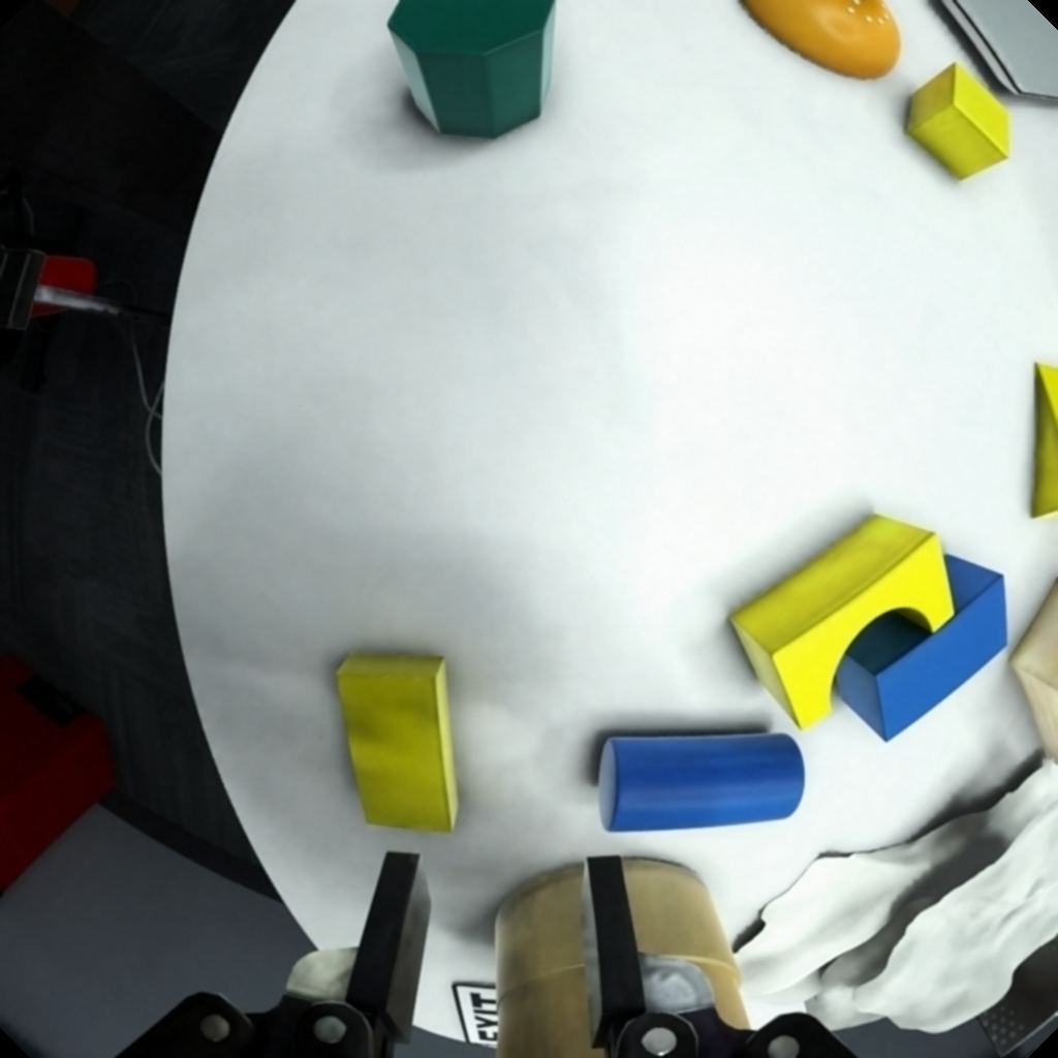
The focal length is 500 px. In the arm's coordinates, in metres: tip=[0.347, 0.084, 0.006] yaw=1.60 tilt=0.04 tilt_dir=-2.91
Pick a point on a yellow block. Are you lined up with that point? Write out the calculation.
Yellow block: pixel (406, 738)
Spot straight below the gripper: (513, 729)
Error right in the picture ≈ -0.031 m
Error up in the picture ≈ 0.006 m
Picture right, in the arm's axes = (cos(yaw), sin(yaw)) = (cos(1.60), sin(1.60)) = (-0.029, 1.000)
Picture up, in the arm's axes = (-sin(yaw), cos(yaw)) = (-1.000, -0.029)
Move = error right × picture right + error up × picture up = -0.031 × (-0.029, 1.000) + 0.006 × (-1.000, -0.029) = (-0.005, -0.031) m
Goal = tip + move = (0.347, 0.084) + (-0.005, -0.031) = (0.342, 0.053) m
Distance to move = √((-0.005)² + (-0.031)²) = 0.031 m
Lined up (within 0.02 m)? 0.031 ≥ 0.02, so no
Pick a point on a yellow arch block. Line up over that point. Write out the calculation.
Yellow arch block: pixel (794, 636)
Spot straight below the gripper: (513, 729)
Error right in the picture ≈ 0.071 m
Error up in the picture ≈ 0.043 m
Picture right, in the arm's axes = (cos(yaw), sin(yaw)) = (cos(1.60), sin(1.60)) = (-0.029, 1.000)
Picture up, in the arm's axes = (-sin(yaw), cos(yaw)) = (-1.000, -0.029)
Move = error right × picture right + error up × picture up = 0.071 × (-0.029, 1.000) + 0.043 × (-1.000, -0.029) = (-0.045, 0.070) m
Goal = tip + move = (0.347, 0.084) + (-0.045, 0.070) = (0.302, 0.154) m
Distance to move = √((-0.045)² + 0.070²) = 0.083 m
Lined up before the move (within 0.02 m)? 0.083 ≥ 0.02, so no
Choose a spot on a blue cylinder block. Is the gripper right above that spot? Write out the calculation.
Blue cylinder block: pixel (730, 777)
Spot straight below the gripper: (513, 729)
Error right in the picture ≈ 0.063 m
Error up in the picture ≈ -0.003 m
Picture right, in the arm's axes = (cos(yaw), sin(yaw)) = (cos(1.60), sin(1.60)) = (-0.029, 1.000)
Picture up, in the arm's axes = (-sin(yaw), cos(yaw)) = (-1.000, -0.029)
Move = error right × picture right + error up × picture up = 0.063 × (-0.029, 1.000) + (-0.003) × (-1.000, -0.029) = (0.001, 0.063) m
Goal = tip + move = (0.347, 0.084) + (0.001, 0.063) = (0.348, 0.147) m
Distance to move = √(0.001² + 0.063²) = 0.063 m
Lined up (within 0.02 m)? 0.063 ≥ 0.02, so no
